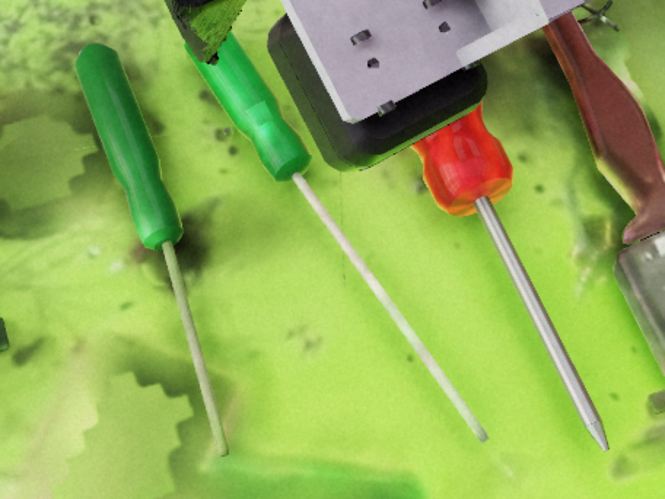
Question: Give me the depth of the green handled screwdriver @ (260,111). Reply in plain English.
Answer: About 16.5 inches from the camera.

Question: How far back from the lens is point (533,231)? Reply in plain English.
Answer: It's 16.9 inches away.

Question: In three-dimensional space, how far apart are the green handled screwdriver @ (260,111) and the red handled screwdriver @ (467,175)? Reply in plain English.
Answer: Around 3.0 inches, point to point.

